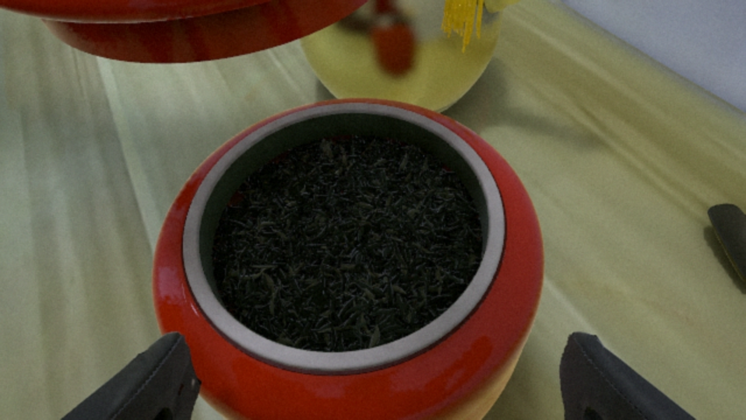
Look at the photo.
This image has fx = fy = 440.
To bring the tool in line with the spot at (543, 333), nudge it right.
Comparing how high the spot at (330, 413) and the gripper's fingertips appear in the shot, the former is lower.
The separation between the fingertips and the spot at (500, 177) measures 7cm.
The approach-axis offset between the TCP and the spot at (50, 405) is 5cm.
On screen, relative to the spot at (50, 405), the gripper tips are higher.
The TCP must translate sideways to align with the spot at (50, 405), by 15cm left.
